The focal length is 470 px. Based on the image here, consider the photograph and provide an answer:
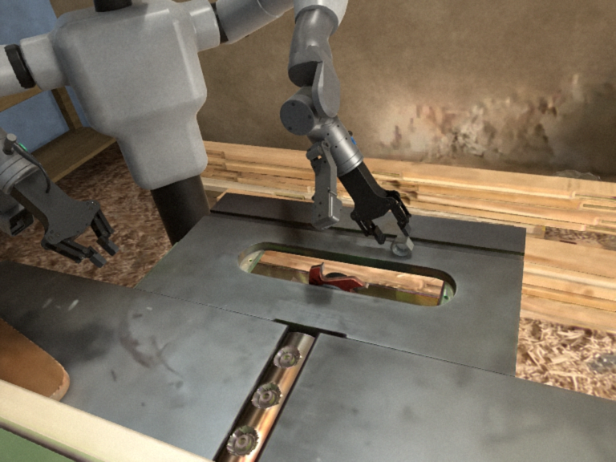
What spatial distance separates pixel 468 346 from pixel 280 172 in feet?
5.902

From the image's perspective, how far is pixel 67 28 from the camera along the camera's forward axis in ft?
2.826

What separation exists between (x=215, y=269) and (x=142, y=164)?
0.354 metres

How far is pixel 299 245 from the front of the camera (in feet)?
2.881

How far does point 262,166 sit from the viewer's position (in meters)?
2.390

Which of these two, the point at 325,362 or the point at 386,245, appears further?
the point at 386,245

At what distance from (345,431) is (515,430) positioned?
0.199m

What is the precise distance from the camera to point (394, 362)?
644 millimetres

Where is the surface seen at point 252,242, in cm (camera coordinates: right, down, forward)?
(-10.8, 2.3, 90.6)

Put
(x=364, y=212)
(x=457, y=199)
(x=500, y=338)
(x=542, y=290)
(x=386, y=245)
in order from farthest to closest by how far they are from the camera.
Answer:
(x=457, y=199)
(x=542, y=290)
(x=386, y=245)
(x=364, y=212)
(x=500, y=338)

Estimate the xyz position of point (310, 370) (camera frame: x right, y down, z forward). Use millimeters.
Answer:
(3, 194, 652)

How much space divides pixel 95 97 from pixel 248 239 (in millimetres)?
412

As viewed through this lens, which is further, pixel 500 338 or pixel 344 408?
pixel 500 338

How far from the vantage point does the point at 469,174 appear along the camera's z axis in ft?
6.583

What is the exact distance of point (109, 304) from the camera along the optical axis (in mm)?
819

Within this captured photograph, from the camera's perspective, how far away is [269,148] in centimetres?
245.2

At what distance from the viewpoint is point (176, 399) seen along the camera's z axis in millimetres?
643
